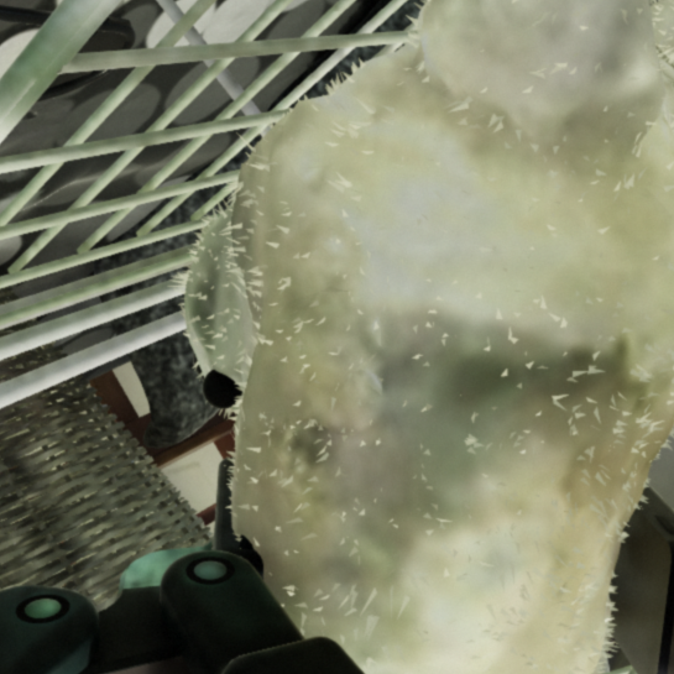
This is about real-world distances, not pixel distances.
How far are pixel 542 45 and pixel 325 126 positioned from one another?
28mm

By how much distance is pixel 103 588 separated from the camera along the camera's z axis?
1.866ft

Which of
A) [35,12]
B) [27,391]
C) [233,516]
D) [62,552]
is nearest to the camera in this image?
[233,516]

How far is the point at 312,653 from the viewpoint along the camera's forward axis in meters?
0.10

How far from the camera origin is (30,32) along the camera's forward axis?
46.5cm

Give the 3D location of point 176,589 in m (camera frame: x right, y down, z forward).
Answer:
(-0.018, 0.029, 0.114)

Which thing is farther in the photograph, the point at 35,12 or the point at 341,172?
the point at 35,12

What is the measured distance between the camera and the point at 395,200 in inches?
4.69

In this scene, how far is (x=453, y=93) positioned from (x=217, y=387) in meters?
0.06

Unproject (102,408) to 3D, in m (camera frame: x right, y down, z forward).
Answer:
(-0.160, 0.049, 0.682)

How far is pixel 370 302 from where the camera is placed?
11.9cm

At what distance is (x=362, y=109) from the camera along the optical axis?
0.12m

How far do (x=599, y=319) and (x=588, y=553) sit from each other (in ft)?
0.10

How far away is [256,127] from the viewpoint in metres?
0.27

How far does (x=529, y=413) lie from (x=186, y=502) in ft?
1.92

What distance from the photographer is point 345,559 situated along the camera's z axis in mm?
121

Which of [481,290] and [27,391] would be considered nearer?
[481,290]

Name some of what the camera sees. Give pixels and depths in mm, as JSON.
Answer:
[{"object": "cream plush animal", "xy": [414, 313], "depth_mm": 117}]
